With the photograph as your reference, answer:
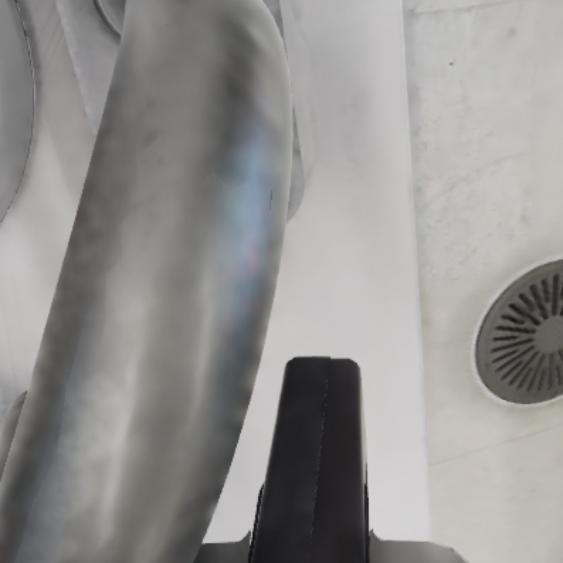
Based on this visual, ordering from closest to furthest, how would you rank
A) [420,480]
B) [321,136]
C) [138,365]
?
1. [138,365]
2. [321,136]
3. [420,480]

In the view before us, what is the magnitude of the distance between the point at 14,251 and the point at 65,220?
0.018 meters

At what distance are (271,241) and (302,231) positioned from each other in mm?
171

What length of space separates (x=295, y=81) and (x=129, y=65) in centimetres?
14.9

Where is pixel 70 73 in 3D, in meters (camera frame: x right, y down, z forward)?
(-0.059, -0.059, 0.196)

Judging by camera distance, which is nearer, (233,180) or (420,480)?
(233,180)

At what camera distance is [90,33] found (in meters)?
0.178

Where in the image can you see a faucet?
(50,545)

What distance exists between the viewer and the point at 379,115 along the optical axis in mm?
219

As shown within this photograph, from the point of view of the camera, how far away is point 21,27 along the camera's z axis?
7.35 inches

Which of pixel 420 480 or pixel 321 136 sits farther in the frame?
pixel 420 480

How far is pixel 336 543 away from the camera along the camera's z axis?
0.073 metres

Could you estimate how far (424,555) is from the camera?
73mm

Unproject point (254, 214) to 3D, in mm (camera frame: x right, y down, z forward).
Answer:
(-2, -6, 61)

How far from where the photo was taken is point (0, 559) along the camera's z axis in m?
0.063

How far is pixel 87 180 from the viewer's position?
0.209 ft

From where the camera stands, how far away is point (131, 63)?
2.64 inches

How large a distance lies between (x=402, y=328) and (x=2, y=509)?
0.210 meters
